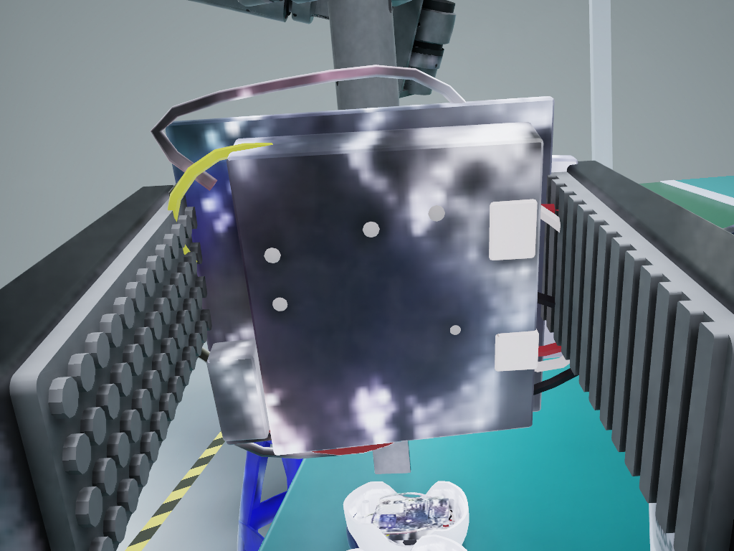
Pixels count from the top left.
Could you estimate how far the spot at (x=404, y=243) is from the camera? The depth is 9.5cm.
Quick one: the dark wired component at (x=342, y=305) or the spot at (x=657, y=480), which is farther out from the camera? The dark wired component at (x=342, y=305) is more distant.
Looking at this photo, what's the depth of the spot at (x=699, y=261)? Around 6.5cm.
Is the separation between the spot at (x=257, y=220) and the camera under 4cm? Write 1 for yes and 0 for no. 0
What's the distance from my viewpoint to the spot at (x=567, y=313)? Roughly 9.5cm from the viewpoint.
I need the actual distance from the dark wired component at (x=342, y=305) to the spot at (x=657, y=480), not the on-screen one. roughly 4.5cm
